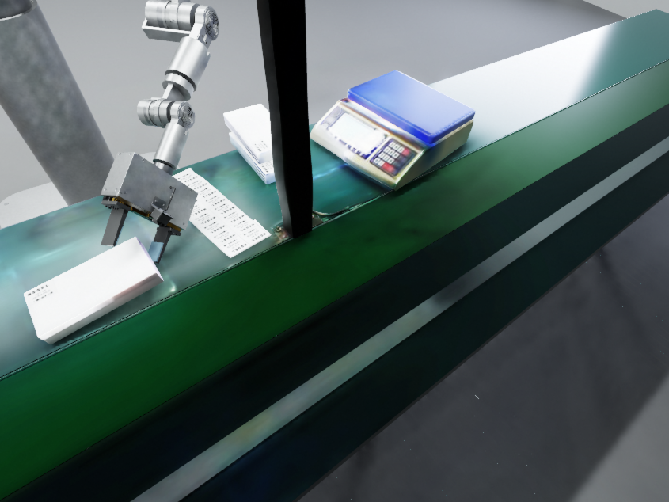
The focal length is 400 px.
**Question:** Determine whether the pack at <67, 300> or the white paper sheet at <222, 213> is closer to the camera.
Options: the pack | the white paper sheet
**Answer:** the pack

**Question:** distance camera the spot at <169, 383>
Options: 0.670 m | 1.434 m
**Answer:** 0.670 m

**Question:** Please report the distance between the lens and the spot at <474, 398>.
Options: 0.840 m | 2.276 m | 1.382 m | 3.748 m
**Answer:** 1.382 m

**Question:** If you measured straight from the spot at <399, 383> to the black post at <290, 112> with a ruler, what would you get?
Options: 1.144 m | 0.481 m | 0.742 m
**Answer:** 0.481 m

